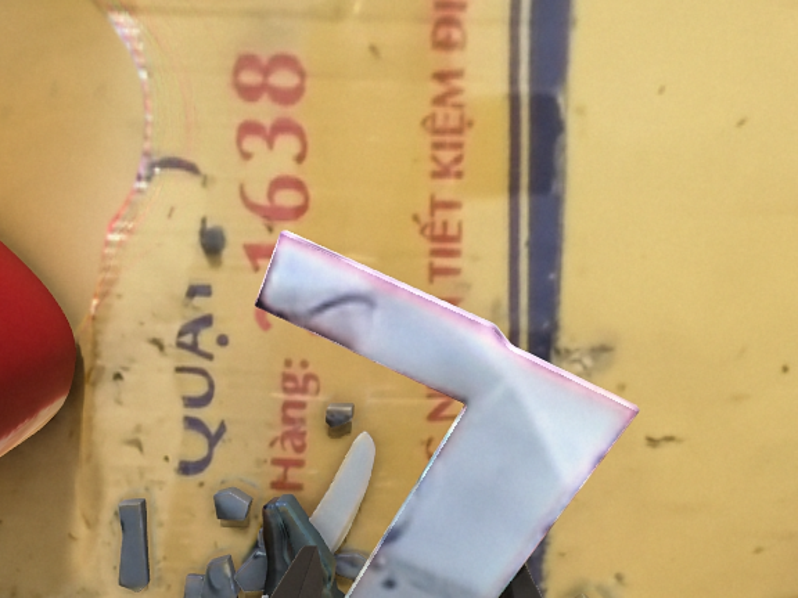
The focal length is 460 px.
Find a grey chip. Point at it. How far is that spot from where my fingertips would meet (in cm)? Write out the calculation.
Where the fingertips would meet: at (409, 559), depth ~ 10.9 cm
Grey chip: at (137, 536), depth ~ 23.0 cm
Forward = object depth - fingertip depth = 23.0 - 10.9 = 12.1 cm
Right of the fingertips ~ -13.9 cm
Down from the fingertips ~ 5.6 cm
Distance = sqrt(forward**2 + right**2 + down**2) = sqrt(12.1**2 + (-13.9)**2 + 5.6**2) = 19.3 cm
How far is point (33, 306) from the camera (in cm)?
20.3
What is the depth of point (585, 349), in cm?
22.8
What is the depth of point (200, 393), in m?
0.231
